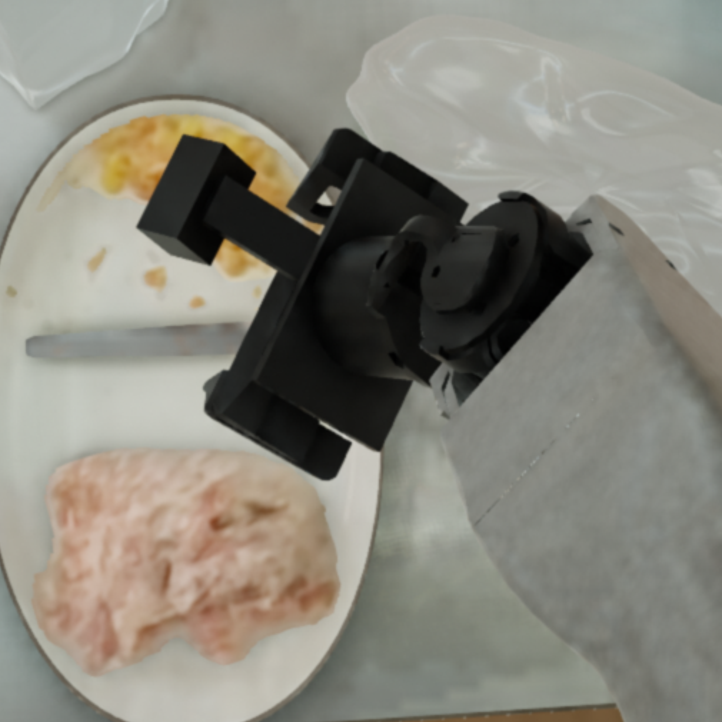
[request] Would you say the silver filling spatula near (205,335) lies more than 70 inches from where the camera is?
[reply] no
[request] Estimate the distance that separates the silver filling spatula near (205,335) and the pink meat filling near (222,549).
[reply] about 4.3 inches
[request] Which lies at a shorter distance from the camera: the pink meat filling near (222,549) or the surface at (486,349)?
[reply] the surface at (486,349)
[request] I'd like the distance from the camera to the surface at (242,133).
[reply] about 41.2 inches
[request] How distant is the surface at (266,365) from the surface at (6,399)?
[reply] about 9.5 inches
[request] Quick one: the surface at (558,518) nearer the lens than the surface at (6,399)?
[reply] yes
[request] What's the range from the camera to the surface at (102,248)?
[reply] about 41.4 inches
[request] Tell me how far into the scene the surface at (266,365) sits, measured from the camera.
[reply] about 32.6 inches
